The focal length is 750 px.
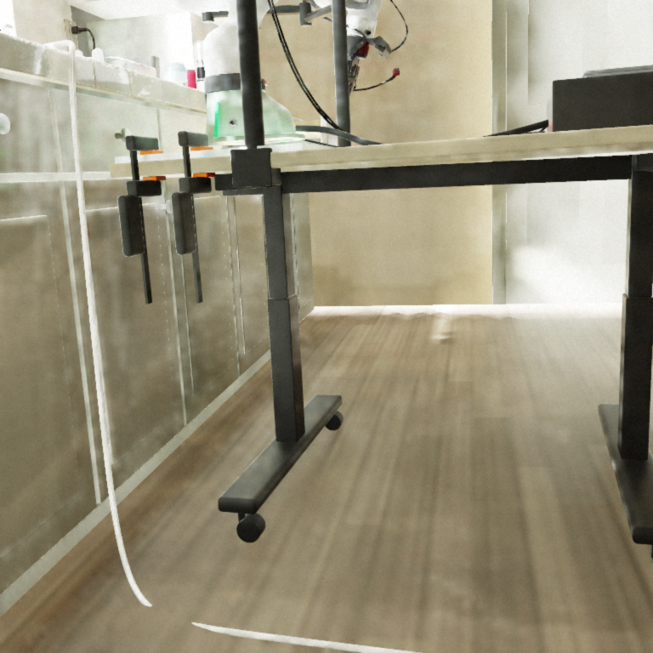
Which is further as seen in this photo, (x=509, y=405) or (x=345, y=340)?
(x=345, y=340)

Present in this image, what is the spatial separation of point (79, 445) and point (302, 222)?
188.1 cm

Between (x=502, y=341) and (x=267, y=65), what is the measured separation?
1.896 metres

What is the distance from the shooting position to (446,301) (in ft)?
12.786

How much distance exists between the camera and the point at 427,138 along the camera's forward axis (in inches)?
147.59

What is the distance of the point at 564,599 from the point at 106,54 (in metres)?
2.173

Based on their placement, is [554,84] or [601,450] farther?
[601,450]

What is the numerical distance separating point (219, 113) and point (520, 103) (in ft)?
8.004

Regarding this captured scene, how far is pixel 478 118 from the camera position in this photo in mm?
3686

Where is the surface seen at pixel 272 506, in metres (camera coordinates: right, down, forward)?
(-0.116, 0.387, 1.609)

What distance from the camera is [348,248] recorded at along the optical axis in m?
3.936

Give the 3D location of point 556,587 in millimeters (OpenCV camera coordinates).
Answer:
(383, 436, 1248)

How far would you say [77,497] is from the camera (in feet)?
4.268

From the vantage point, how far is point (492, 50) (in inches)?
141.51

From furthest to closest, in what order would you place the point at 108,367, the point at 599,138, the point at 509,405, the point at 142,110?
1. the point at 509,405
2. the point at 142,110
3. the point at 108,367
4. the point at 599,138

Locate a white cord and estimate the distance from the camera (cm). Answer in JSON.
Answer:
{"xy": [71, 102], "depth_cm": 119.7}

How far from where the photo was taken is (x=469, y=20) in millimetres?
3602

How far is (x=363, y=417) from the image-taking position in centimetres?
217.0
